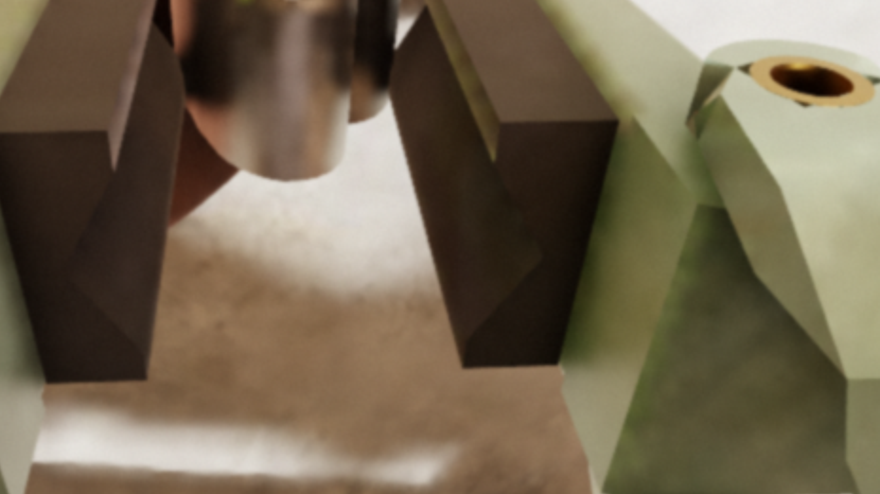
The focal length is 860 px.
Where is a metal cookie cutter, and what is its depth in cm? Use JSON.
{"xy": [320, 57], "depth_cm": 8.3}
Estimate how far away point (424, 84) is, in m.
0.090
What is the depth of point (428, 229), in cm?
7.9
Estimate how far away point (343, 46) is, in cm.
8.4
